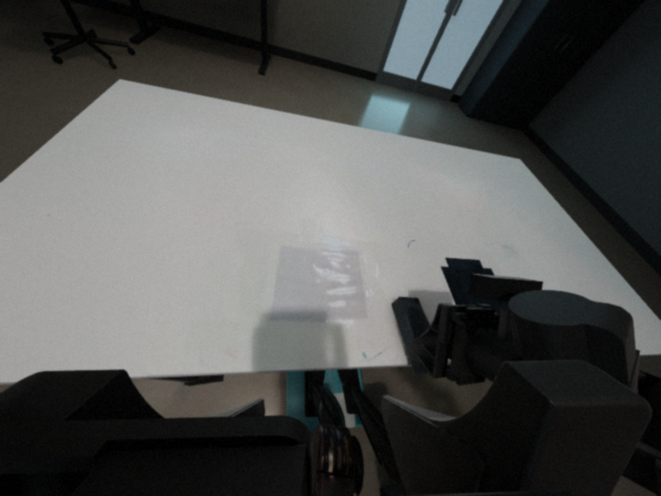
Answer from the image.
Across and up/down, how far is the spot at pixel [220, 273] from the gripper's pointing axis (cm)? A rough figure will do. left 19 centimeters and down 2 centimeters
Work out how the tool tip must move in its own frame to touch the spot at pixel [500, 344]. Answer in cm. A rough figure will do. right 20 centimeters, down 4 centimeters and forward 10 centimeters
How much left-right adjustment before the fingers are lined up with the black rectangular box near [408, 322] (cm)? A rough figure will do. right 15 centimeters
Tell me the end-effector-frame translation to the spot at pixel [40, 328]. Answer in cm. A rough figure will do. left 39 centimeters, down 6 centimeters and forward 16 centimeters
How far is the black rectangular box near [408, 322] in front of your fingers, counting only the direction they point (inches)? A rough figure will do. 9 inches
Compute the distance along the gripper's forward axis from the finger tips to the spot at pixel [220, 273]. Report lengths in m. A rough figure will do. 0.27 meters
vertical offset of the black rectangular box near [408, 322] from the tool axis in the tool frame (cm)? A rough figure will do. down 10 centimeters
